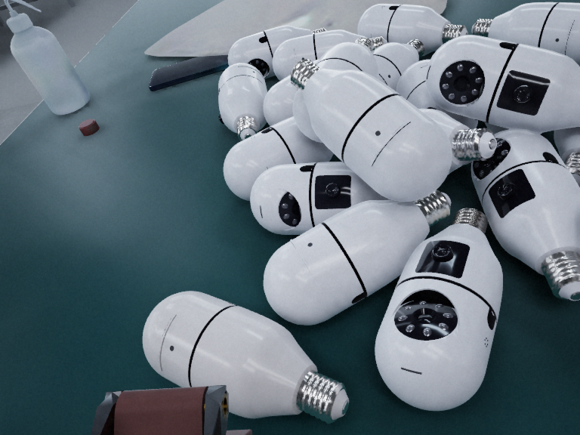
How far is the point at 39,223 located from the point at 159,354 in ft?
1.15

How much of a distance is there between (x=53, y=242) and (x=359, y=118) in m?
0.40

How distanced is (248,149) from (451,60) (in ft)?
0.64

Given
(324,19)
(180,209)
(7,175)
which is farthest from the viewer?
(324,19)

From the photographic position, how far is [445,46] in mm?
372

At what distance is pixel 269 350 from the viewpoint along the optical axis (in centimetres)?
27.3

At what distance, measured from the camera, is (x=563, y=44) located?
47.7 centimetres

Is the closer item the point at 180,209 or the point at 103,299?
the point at 103,299

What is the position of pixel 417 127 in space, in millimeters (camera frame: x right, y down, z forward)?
(86, -61, 300)

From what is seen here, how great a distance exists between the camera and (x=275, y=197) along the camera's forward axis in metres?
0.38

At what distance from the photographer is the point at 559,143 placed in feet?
1.24

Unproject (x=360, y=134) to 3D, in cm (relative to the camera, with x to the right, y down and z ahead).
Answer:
(5.0, -5.9, 31.3)

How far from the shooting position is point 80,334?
401 mm

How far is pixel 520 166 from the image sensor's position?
32.4 centimetres

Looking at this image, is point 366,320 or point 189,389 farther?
point 366,320

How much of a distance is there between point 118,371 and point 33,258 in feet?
0.72

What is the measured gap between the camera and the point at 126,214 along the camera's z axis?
1.704ft

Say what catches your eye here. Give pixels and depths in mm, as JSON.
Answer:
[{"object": "white bottle", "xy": [54, 91], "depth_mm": 754}, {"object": "black phone", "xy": [219, 64], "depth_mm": 756}]
